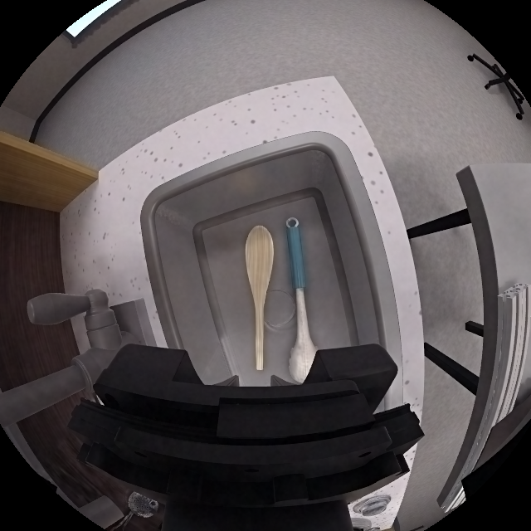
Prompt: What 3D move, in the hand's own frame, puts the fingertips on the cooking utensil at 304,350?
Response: Right: 4.7 cm / down: 1.3 cm / forward: 4.5 cm.

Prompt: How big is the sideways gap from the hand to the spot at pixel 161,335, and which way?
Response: Left: 8.3 cm.

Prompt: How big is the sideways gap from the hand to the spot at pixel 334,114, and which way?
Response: Right: 6.9 cm.

